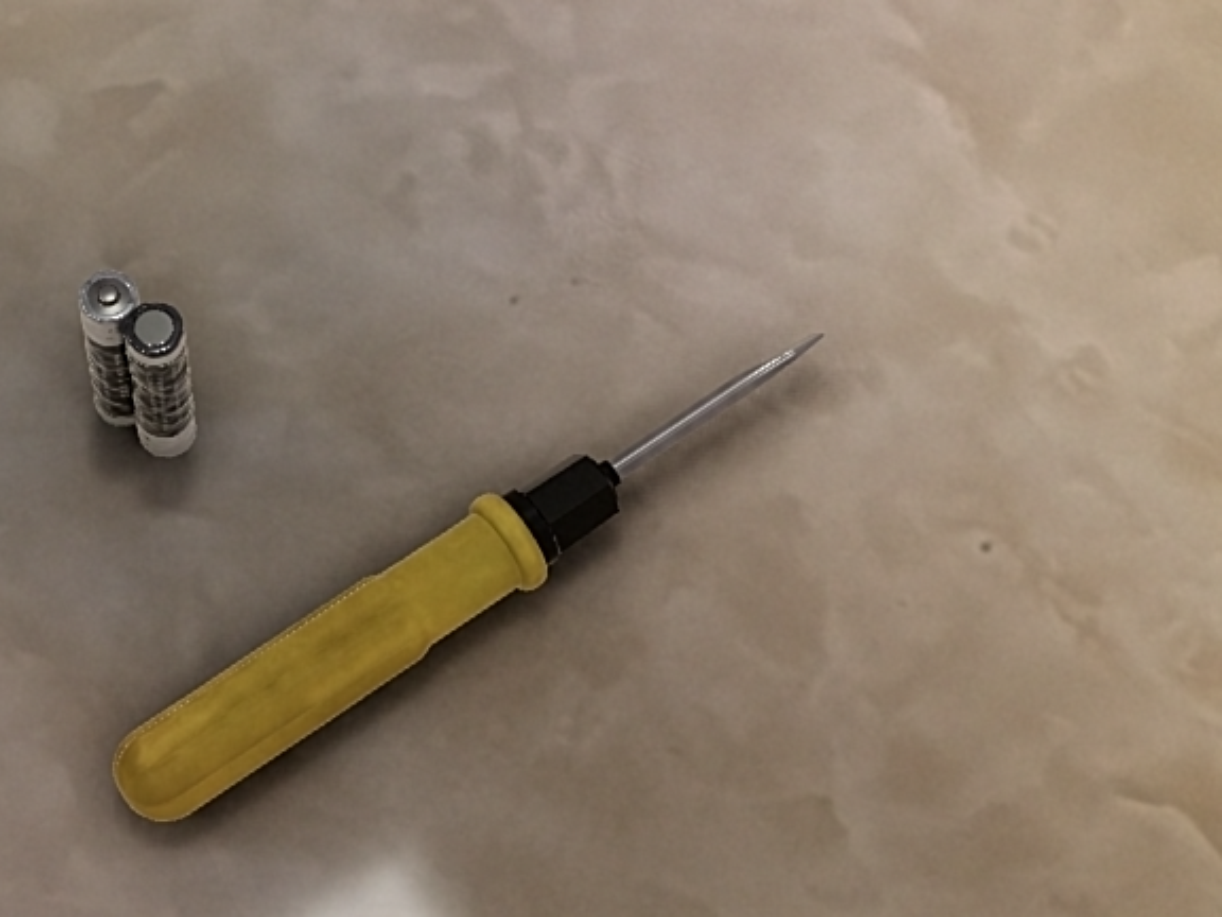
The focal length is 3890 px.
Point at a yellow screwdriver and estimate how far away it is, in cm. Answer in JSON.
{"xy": [325, 654], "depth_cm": 66.2}
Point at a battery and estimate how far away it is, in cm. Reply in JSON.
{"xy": [153, 368], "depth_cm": 66.0}
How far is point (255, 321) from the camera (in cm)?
70.7
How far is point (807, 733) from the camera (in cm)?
67.5
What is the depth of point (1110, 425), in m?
0.699
